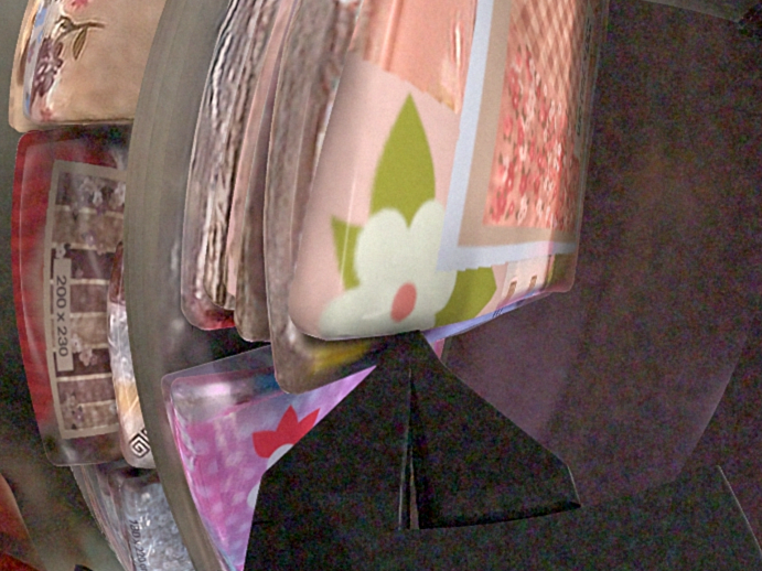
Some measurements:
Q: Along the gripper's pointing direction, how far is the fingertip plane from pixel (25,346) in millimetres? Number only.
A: 62
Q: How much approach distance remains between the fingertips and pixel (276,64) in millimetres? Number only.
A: 18
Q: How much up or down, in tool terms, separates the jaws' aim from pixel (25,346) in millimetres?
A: down: 83
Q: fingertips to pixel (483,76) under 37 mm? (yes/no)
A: No
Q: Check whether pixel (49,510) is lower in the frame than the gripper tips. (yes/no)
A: Yes
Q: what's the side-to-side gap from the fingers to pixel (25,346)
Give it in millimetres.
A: left: 375
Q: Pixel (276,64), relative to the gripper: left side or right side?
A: left
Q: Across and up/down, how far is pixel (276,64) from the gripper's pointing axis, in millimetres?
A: left: 36 / up: 84
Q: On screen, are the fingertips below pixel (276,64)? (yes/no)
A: Yes
